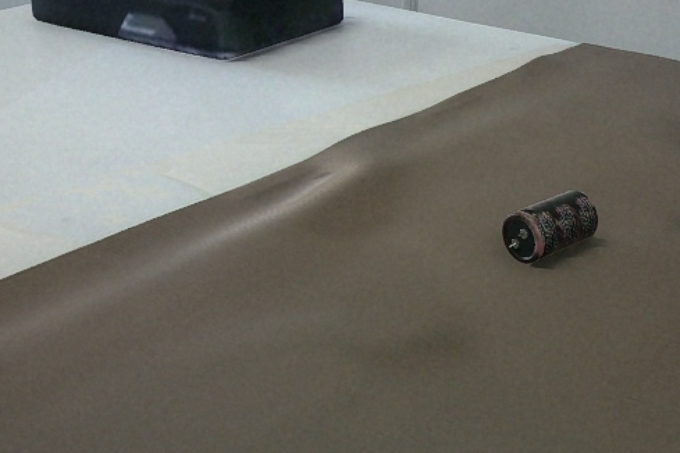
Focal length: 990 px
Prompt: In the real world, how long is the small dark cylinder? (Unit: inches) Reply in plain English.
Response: That's around 2.2 inches.

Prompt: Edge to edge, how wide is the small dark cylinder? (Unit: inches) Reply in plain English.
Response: Looks like 1.1 inches.

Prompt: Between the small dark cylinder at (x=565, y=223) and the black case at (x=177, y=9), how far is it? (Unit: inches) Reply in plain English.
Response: Close to 20.5 inches.

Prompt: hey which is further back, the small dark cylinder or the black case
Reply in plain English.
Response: It would be the black case.

